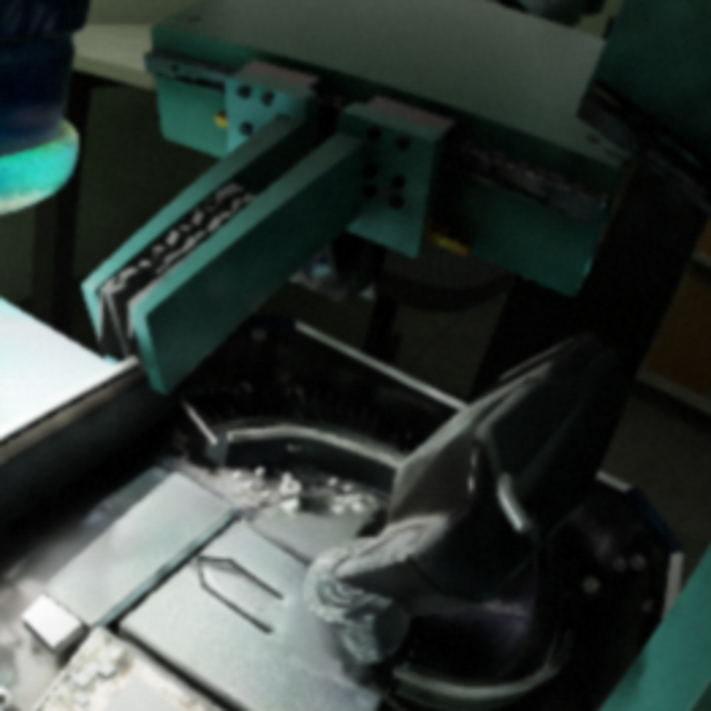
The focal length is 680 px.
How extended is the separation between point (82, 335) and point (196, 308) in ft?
5.525

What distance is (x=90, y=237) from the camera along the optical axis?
6.257ft

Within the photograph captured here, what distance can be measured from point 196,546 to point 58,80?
0.088 m

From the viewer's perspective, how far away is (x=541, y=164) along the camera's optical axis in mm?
159

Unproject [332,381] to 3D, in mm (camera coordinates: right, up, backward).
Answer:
(-6, -6, -169)

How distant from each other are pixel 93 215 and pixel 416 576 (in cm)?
199.9

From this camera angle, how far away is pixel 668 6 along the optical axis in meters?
0.079

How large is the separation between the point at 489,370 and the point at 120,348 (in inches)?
20.70

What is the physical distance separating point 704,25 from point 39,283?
146.0 cm

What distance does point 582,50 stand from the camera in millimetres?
197

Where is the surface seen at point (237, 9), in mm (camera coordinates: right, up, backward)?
(-40, 114, -201)

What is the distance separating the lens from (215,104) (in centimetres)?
20.2

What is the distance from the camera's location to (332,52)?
18.0 centimetres

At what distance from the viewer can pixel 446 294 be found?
1.243 m

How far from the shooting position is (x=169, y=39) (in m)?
0.193

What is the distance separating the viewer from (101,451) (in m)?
0.137

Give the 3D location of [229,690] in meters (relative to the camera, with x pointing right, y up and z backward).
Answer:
(-0.021, -0.053, -0.097)

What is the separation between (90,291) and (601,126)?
0.330 ft
